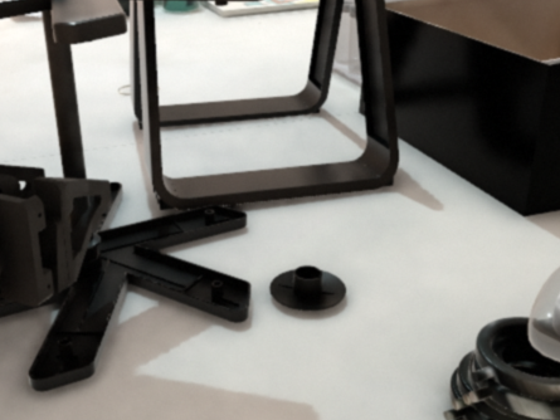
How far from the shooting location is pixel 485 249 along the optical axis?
0.548 m

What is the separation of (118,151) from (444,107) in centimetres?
32.0

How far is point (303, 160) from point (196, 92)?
0.860ft

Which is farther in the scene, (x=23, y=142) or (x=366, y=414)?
(x=23, y=142)

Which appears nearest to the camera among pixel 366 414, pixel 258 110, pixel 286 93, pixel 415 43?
pixel 366 414

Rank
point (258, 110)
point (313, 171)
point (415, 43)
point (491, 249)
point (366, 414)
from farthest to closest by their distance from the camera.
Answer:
1. point (258, 110)
2. point (415, 43)
3. point (313, 171)
4. point (491, 249)
5. point (366, 414)

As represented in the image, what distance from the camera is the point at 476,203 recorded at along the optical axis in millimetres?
618

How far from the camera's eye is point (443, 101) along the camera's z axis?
66.9 centimetres

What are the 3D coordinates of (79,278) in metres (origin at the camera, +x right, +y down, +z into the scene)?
(-0.141, 0.048, 0.499)

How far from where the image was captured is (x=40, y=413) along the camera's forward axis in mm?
383

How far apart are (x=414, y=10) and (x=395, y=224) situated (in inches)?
12.18

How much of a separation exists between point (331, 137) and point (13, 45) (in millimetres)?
668

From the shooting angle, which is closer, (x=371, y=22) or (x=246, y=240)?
(x=246, y=240)

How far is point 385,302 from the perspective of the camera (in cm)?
48.4

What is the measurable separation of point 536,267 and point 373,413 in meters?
0.199

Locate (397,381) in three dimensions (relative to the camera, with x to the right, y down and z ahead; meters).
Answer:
(0.064, 0.095, 0.413)

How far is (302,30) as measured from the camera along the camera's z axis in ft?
3.996

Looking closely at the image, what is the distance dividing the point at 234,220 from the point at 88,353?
17.9 cm

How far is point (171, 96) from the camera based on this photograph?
894 millimetres

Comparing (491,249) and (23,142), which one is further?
(23,142)

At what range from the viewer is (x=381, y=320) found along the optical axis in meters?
0.466

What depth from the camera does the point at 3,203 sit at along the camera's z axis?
0.384 metres

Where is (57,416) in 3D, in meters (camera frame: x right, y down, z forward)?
(-0.119, 0.111, 0.381)
